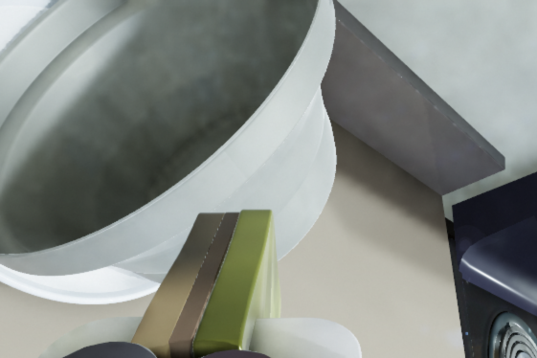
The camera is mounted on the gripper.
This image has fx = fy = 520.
Given the gripper's current pointing direction, how far ahead of the fingertips is point (x=111, y=154)? ~0.247 m
What is the current distance between the fingertips and point (x=40, y=75)? ~0.299 m
Quick one: lateral offset from the jaws to point (x=111, y=154)? 0.131 m to the left
right shift needed to reach point (x=75, y=56)? no
Report the distance point (x=75, y=56) lies ahead of the fingertips along the gripper's heading. ~0.259 m
